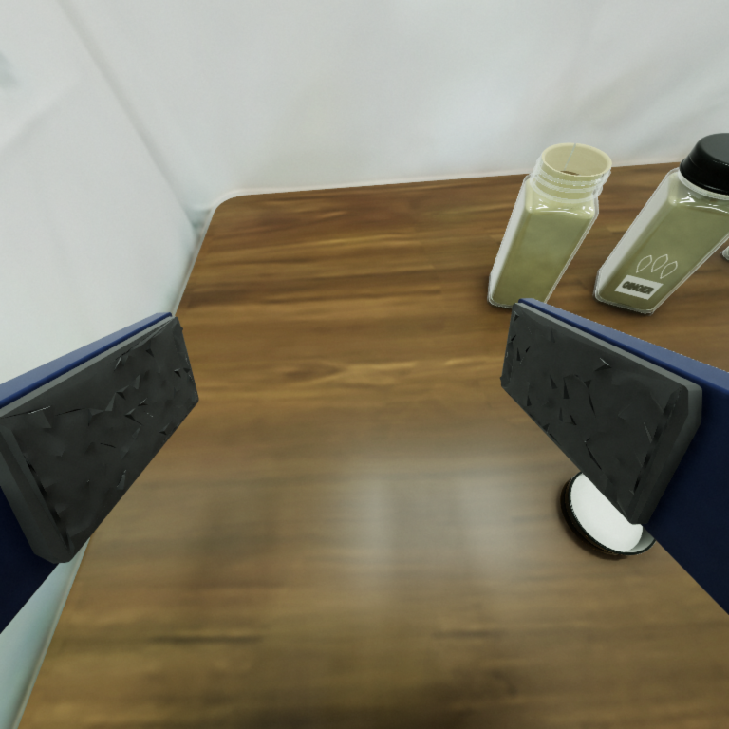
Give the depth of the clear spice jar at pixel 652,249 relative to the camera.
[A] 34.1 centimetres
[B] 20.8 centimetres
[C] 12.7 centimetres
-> [B]
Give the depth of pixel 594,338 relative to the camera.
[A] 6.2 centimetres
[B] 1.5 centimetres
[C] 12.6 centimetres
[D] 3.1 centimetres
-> [A]
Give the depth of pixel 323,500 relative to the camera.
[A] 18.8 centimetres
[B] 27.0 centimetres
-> [A]
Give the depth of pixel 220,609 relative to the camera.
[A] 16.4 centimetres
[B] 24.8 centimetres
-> [A]
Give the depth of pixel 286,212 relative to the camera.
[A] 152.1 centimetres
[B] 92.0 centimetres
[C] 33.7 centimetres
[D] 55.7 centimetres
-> [C]
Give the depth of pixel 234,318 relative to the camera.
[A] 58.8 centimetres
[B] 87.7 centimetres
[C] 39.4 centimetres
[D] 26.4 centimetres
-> [D]
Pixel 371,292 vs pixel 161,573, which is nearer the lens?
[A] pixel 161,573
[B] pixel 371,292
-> [A]
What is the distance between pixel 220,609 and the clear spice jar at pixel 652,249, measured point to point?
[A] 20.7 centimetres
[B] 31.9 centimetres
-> [B]
